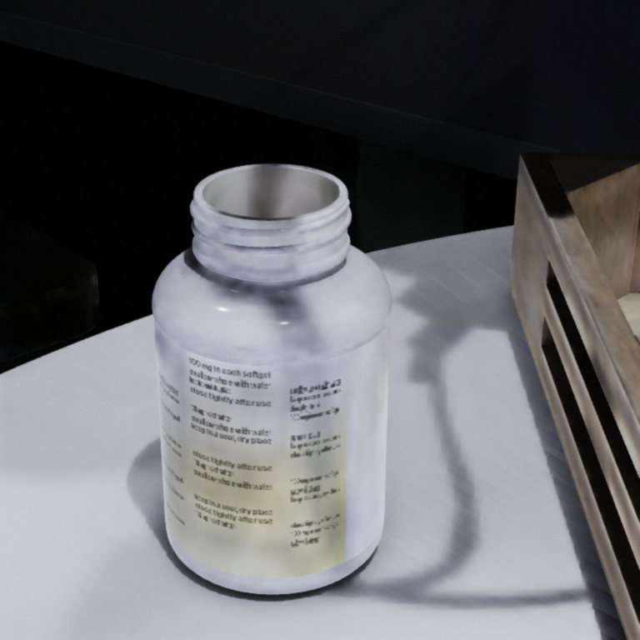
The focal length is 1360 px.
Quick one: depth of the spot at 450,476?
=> 376 mm
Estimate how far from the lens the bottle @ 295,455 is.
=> 308 mm
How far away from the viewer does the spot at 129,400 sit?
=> 412 mm
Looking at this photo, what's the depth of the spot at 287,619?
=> 322 mm
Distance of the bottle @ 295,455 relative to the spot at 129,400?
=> 117 mm
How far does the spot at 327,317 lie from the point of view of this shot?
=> 298 mm
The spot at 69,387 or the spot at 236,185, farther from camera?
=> the spot at 69,387
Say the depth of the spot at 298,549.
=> 320 mm
